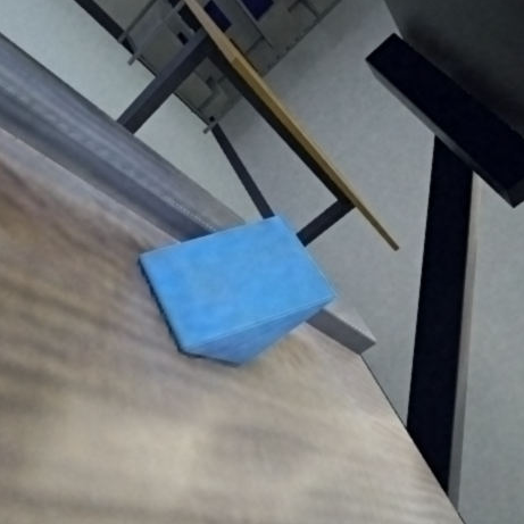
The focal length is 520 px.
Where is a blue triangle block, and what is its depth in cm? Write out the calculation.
Position in the image: (247, 266)
Edge pixels: (217, 233), (269, 346)
Apparent size = √((269 - 217)² + (346 - 233)²) = 124 px
Real size ≈ 3.2 cm
Depth = focal length × real size / apparent size = 520 × 3.2 / 124 = 13.4 cm
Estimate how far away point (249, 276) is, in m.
0.127
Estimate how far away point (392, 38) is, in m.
0.289
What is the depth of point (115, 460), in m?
0.078
